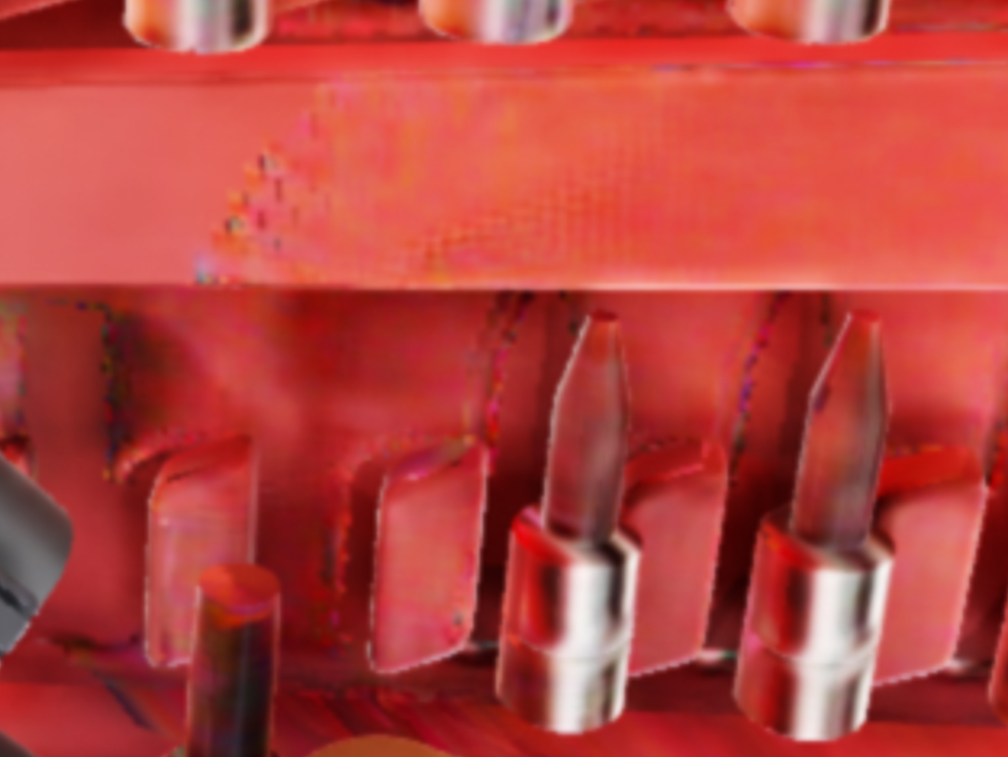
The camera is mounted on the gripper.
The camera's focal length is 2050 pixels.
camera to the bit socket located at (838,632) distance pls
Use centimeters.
From the lens, the bit socket located at (838,632) is about 17.4cm away.
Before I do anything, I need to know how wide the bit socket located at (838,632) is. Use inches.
The real width of the bit socket located at (838,632) is roughly 0.4in.
